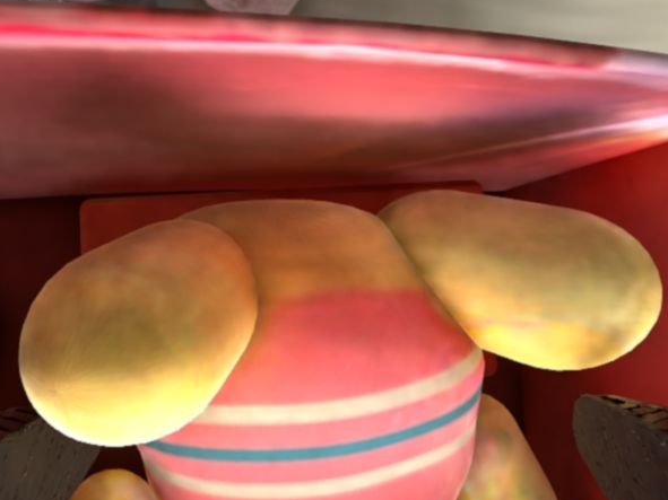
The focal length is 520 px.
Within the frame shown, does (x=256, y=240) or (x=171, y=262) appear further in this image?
(x=256, y=240)

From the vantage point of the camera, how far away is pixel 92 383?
6.9cm

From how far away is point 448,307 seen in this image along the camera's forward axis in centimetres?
11.0

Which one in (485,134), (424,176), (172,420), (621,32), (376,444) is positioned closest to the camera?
(172,420)

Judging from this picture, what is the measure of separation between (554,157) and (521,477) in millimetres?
90

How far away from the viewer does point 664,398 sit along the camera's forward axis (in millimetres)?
137

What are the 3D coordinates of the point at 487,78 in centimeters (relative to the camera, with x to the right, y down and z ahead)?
(2.8, -3.2, 9.4)

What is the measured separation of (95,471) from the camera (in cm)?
18.1

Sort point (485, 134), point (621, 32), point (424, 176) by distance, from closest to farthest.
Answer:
point (485, 134) < point (424, 176) < point (621, 32)

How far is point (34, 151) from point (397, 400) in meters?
0.106

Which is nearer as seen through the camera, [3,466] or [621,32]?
[3,466]

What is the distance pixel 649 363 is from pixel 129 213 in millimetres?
157

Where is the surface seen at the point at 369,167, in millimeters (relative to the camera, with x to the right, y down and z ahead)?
(11, -26, 165)

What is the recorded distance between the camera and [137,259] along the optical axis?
82 millimetres

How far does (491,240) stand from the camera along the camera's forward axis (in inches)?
4.17

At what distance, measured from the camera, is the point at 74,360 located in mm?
70

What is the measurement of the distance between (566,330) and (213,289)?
6.7 cm

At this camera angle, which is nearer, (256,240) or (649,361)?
(256,240)

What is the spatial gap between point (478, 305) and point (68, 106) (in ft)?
0.298

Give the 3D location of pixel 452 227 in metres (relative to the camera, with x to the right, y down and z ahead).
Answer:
(0.026, -0.005, 0.110)

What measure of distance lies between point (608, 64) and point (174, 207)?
124 mm

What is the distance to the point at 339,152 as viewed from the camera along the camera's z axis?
0.145 metres

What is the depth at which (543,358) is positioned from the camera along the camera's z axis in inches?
4.16
